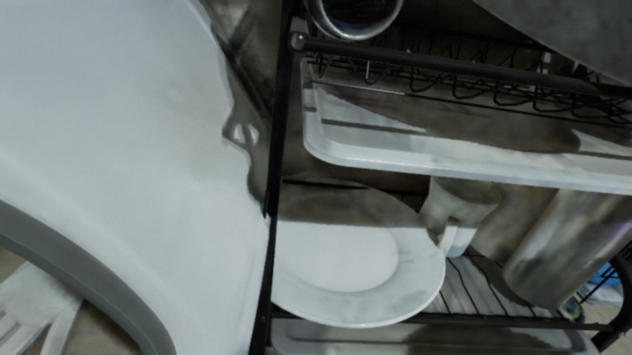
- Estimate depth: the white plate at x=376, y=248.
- 40.0 cm
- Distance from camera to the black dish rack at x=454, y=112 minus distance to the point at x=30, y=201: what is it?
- 20.0 cm
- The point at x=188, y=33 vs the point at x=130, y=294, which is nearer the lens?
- the point at x=130, y=294
